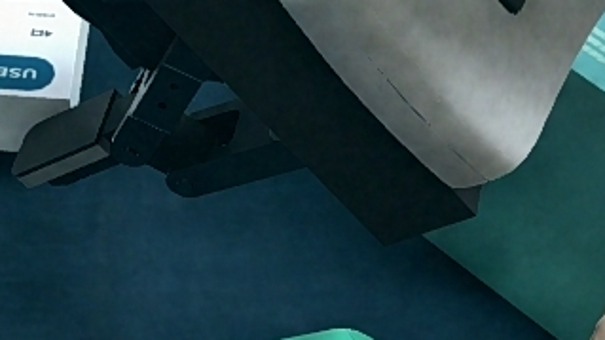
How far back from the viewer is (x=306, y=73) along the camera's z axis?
1.061ft

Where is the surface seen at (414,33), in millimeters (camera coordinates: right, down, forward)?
(21, -26, 301)

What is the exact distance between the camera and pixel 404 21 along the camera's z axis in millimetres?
300

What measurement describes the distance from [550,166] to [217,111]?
0.106 metres

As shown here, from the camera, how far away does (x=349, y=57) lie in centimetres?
30.4

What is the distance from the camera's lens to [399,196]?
1.137 feet

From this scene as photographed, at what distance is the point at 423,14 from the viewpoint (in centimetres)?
30.3

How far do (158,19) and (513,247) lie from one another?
161 mm

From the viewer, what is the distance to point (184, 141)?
0.461 meters

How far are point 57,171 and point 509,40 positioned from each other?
19.0 cm

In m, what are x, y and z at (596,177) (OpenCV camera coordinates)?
(0.089, 0.002, 0.482)

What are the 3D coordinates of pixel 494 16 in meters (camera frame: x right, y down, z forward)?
(0.038, -0.031, 0.317)

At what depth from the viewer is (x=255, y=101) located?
333 mm

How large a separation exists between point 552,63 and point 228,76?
6.8 cm

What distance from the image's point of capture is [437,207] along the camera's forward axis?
0.347 meters

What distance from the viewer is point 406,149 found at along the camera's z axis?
0.335 m

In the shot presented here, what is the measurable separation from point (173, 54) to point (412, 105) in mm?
116

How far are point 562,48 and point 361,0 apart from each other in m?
0.058
